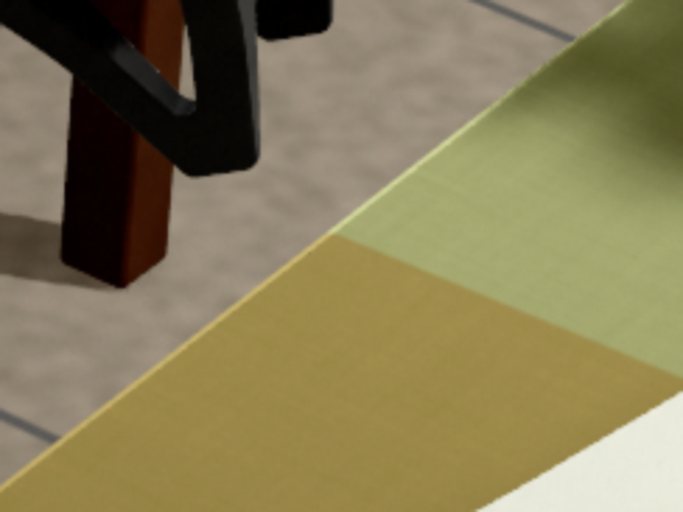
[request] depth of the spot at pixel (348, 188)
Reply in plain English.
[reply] Approximately 8.8 ft.
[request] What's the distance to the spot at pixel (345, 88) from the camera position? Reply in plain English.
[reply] I'd say 9.0 ft.
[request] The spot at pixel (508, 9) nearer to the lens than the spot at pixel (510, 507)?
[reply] no
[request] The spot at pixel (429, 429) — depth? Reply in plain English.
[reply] Around 4.2 ft.
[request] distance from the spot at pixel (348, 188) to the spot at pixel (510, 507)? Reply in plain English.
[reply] My estimate is 4.7 ft.
